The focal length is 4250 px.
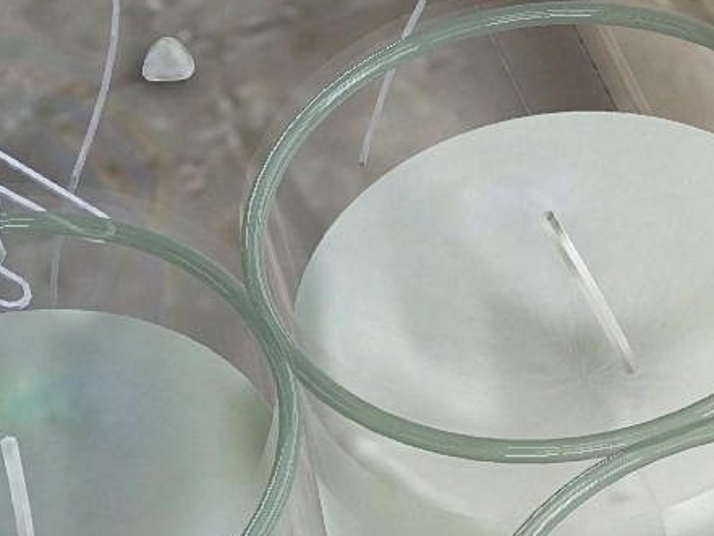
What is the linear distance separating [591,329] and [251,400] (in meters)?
0.049

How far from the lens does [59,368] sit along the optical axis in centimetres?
56.0

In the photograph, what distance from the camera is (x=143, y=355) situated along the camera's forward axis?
1.828ft

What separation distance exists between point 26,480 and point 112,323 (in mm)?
24

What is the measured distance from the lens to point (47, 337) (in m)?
0.561

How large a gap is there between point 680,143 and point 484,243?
3.0 cm

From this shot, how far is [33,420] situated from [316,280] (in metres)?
0.041

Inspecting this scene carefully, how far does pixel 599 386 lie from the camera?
561mm

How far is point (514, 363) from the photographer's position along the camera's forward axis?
1.848 ft

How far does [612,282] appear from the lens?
0.569 meters

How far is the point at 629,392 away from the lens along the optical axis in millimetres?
558

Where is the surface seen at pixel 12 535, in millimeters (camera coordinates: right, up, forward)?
(-45, -35, 553)

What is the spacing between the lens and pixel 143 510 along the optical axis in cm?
54.9

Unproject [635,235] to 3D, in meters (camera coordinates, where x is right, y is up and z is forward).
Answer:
(0.037, 0.004, 0.570)

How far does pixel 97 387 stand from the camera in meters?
0.558

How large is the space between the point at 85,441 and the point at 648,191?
8.3 cm

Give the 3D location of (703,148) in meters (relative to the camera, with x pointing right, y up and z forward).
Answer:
(0.047, 0.016, 0.570)

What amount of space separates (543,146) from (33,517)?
0.281 feet
